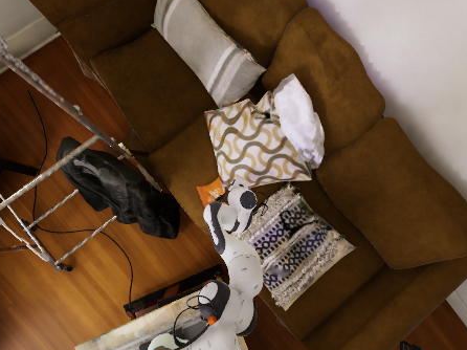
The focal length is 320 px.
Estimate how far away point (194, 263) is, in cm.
202.6
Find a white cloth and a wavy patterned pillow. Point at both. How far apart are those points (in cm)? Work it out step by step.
White cloth: pixel (299, 131), depth ~ 136.2 cm
Wavy patterned pillow: pixel (247, 129), depth ~ 141.1 cm
Difference across the image ~ 22.7 cm
Depth difference = 141.1 - 136.2 = 4.9 cm
Total distance = sqrt(difference across the image**2 + depth difference**2) = sqrt(22.7**2 + 4.9**2) = 23.2 cm
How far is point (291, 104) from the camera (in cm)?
135.5
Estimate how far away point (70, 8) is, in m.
1.329
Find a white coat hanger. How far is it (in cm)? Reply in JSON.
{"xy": [43, 256], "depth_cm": 129.4}
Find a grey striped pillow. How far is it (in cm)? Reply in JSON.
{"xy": [197, 34], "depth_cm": 141.9}
